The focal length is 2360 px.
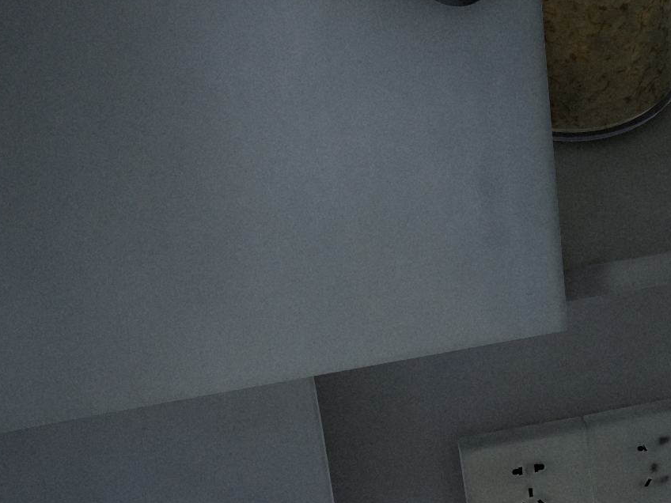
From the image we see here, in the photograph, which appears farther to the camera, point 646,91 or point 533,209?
point 646,91

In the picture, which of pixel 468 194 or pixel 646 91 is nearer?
pixel 468 194

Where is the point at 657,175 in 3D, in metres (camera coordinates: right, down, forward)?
(0.143, -0.034, 1.048)

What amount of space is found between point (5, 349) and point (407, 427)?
63.5cm

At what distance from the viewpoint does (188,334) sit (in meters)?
0.97

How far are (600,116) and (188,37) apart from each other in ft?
0.81

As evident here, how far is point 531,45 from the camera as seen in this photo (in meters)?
0.91

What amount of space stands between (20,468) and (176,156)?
16.39 inches

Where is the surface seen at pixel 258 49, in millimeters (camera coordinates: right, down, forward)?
(-29, -76, 891)

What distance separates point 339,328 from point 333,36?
0.14 meters

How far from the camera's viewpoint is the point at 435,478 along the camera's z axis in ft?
5.25

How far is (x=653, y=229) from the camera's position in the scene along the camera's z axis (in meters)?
1.02

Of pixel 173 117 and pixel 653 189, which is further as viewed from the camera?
pixel 653 189

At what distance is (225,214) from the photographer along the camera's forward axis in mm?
938

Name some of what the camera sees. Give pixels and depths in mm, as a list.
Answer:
- white wall sockets [542, 494]: 1601 mm

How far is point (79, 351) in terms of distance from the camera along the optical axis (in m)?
0.97

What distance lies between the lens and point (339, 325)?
3.221 feet

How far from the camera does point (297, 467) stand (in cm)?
131.6
